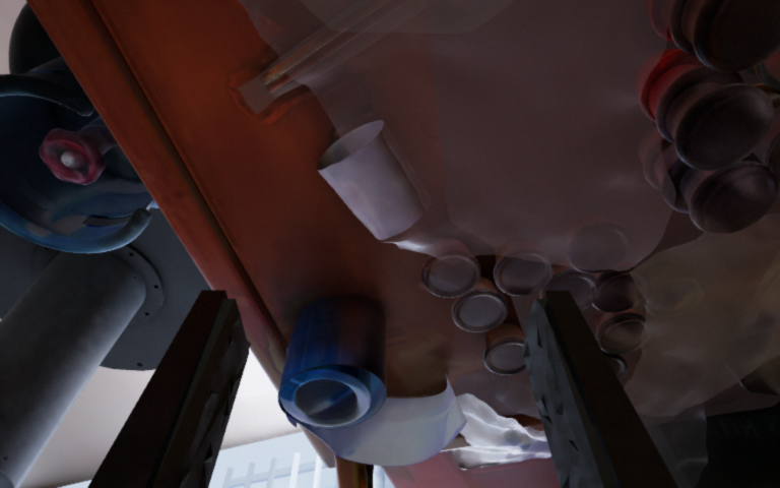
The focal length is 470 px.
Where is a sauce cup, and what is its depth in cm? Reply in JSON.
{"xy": [478, 312], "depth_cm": 35.0}
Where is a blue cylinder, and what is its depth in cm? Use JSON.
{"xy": [369, 432], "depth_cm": 41.2}
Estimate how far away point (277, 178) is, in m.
0.313
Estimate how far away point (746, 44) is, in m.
0.197
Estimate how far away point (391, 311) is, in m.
0.382
